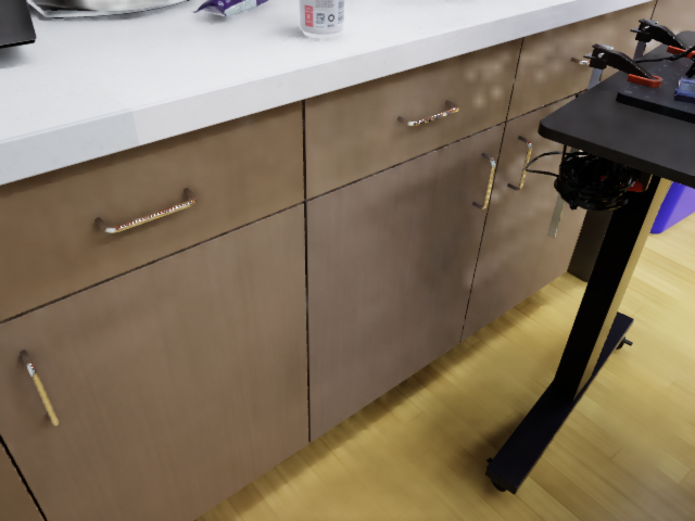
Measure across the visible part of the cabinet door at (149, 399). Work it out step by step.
Physical size ~ 42.9 cm
Opposite edges: (11, 454), (306, 338)
Size in pixels = sqrt((306 - 11)**2 + (454 - 338)**2) = 317 px
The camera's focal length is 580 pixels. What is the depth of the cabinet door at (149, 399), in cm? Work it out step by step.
Depth = focal length * physical size / size in pixels = 580 * 42.9 / 317 = 78.5 cm
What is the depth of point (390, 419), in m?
1.320
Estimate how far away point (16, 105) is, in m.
0.544
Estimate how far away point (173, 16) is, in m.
0.785
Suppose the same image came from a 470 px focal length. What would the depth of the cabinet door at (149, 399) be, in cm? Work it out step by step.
Depth = focal length * physical size / size in pixels = 470 * 42.9 / 317 = 63.6 cm
